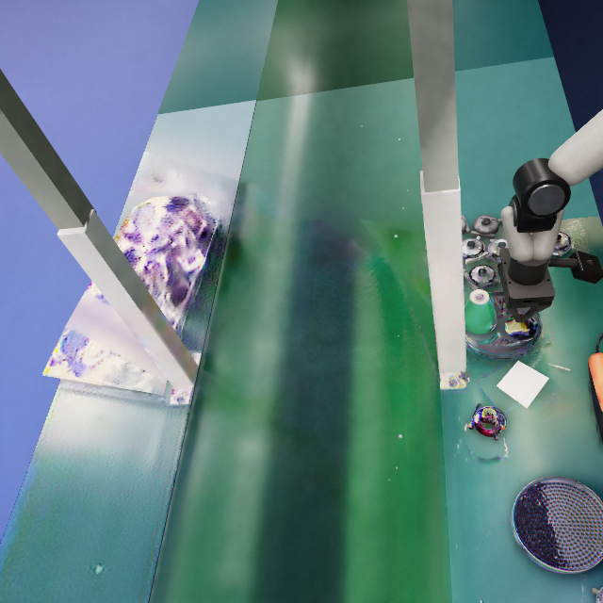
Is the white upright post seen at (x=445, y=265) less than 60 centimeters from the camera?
no

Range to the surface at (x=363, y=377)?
about 109.0 centimeters

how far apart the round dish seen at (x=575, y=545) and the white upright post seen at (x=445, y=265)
about 42.2 centimeters

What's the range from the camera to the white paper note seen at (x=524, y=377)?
about 101.8 centimeters

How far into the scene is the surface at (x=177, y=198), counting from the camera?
about 148.3 centimeters

